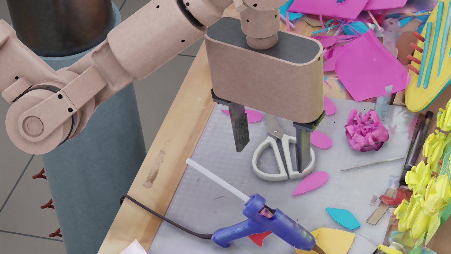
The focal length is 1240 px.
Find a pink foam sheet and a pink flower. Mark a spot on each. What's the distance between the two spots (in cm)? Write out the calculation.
Pink foam sheet: at (382, 69), depth ≈ 186.8 cm
Pink flower: at (355, 130), depth ≈ 174.2 cm
Difference in the image plane ≈ 10.6 cm
Depth difference = 186.8 - 174.2 = 12.6 cm
Total distance = √(difference in the image plane² + depth difference²) = √(10.6² + 12.6²) = 16.5 cm
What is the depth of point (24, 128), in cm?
133.3
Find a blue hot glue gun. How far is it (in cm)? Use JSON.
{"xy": [257, 229], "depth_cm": 158.4}
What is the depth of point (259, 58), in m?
1.466
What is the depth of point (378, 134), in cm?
172.4
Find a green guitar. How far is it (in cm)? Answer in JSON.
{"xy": [424, 213], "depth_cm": 149.7}
